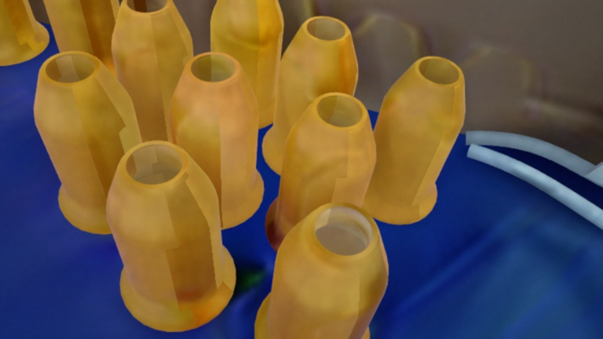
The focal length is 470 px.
### how far behind the bell-shaped sleeve near (x=180, y=201), depth-wise, is the white cables near (x=487, y=138) (cm)? Roughly is fine.
8 cm.

### how far behind the spot at pixel (x=151, y=181), depth-wise, is the spot at pixel (x=213, y=48) (cm)? Roughly is fine.
5 cm.

### how far behind the bell-shaped cap near (x=335, y=250), depth-wise, is the spot at pixel (x=127, y=41) (cm)? Roughly is fine.
2 cm.

### how far behind the spot at pixel (x=162, y=209), depth-wise, is the spot at pixel (x=129, y=10) (cm)? Roughly is fine.
4 cm.

### In this picture, how far from the camera is the spot at pixel (x=46, y=90) (cm)? Roughly is fine.
12 cm.

### How far does the camera sit from the spot at pixel (x=66, y=213) (cm)? Roughly is fine.
15 cm.

### Not the pixel distance, the real one: how far is the bell-shaped cap near (x=335, y=250) from the spot at pixel (x=127, y=41) (cm)? Roughly is fine.
9 cm.

